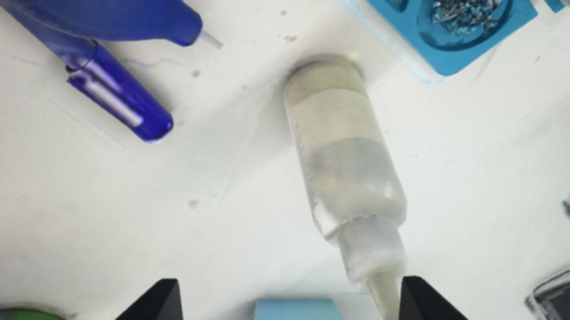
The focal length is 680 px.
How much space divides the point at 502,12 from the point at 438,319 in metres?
0.206

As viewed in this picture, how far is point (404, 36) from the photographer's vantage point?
0.266 meters

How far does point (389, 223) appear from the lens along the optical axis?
0.229 m

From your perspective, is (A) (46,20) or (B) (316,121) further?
(B) (316,121)

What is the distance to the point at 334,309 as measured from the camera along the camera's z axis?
39.7 centimetres

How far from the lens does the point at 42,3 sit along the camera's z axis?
18.9 cm

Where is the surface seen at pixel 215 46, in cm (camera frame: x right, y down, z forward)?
(-2.4, -3.9, 23.3)

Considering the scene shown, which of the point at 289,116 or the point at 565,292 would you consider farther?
the point at 565,292

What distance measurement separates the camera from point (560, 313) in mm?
454

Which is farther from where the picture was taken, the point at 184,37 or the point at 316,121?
the point at 316,121

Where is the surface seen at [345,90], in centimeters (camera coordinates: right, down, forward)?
(2.3, -2.7, 26.1)

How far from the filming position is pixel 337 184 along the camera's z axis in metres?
0.231

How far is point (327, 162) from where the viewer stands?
238 mm

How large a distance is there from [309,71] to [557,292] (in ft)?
0.854

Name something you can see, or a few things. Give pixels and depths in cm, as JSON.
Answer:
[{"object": "needle tip flux bottle", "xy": [351, 139], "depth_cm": 24.3}]

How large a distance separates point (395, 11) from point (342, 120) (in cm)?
4.7

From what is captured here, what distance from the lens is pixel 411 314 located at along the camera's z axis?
0.103 meters

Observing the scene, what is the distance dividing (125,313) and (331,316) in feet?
1.011
